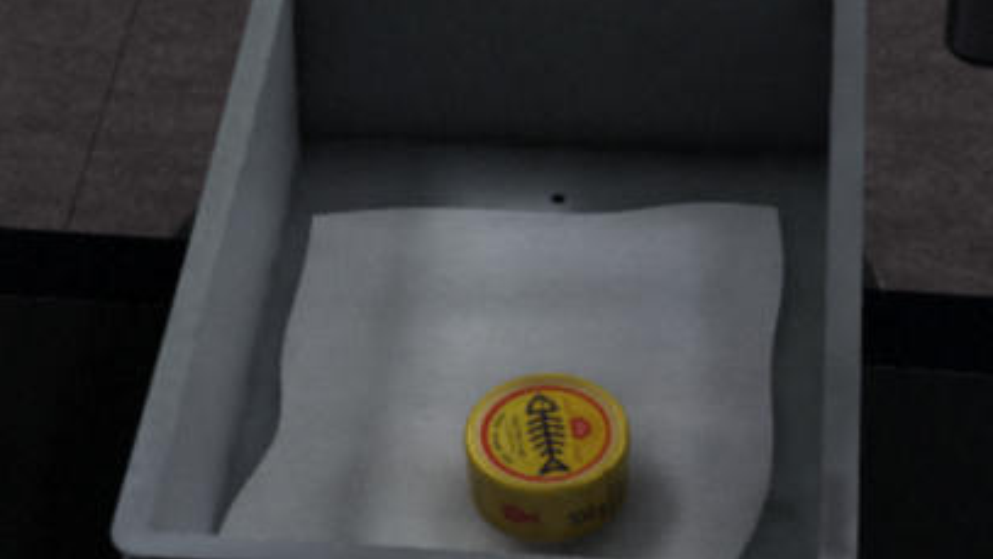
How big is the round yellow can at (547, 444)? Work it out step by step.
True span ≈ 8.0 cm
Edge pixels: (547, 374), (547, 544)
Apparent span = 544 - 374 = 170 px
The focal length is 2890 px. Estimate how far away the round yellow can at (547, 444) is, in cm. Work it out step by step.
Depth = focal length × true span / apparent span = 2890 × 8.0 / 170 = 136.0 cm
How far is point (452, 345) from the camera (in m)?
1.38
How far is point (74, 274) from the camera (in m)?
1.45
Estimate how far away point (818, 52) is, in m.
1.42
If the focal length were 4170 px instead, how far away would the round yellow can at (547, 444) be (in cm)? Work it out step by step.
Depth = focal length × true span / apparent span = 4170 × 8.0 / 170 = 196.2 cm
